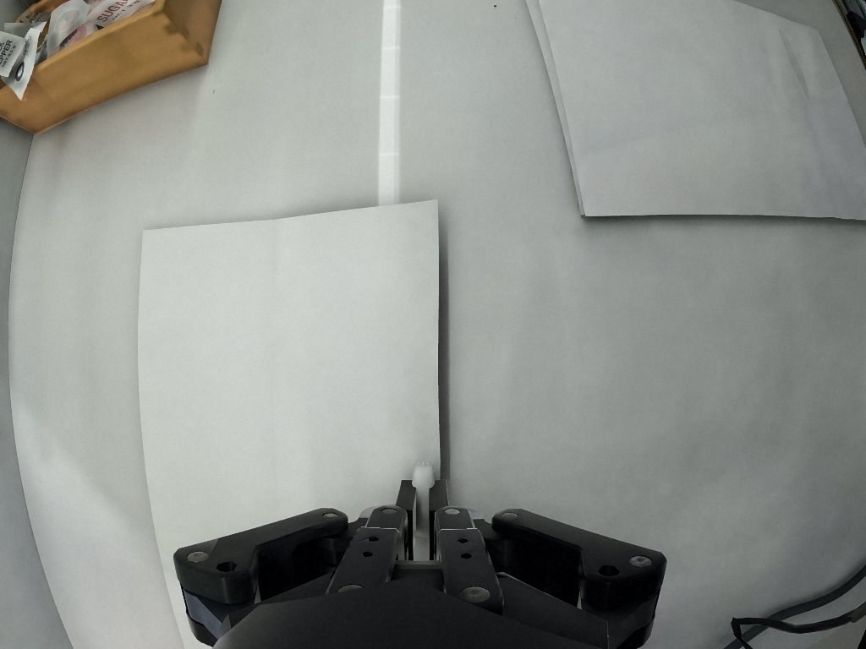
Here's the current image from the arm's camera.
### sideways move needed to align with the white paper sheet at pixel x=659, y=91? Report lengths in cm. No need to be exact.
Right 14 cm.

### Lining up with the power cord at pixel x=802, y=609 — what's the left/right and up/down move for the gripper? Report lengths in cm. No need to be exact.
Right 28 cm, then down 14 cm.

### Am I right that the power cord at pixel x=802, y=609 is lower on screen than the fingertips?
Yes.

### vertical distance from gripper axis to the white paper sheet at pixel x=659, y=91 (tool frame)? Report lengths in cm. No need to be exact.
Up 22 cm.

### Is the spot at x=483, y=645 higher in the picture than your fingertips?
No.

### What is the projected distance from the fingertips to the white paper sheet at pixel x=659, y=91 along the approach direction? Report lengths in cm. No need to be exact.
2 cm.

